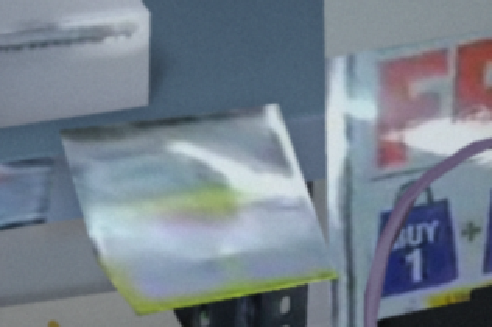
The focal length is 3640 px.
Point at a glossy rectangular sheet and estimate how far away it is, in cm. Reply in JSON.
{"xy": [212, 172], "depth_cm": 162.8}
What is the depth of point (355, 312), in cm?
168.5
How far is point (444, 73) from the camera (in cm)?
163.8
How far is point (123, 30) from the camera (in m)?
1.618
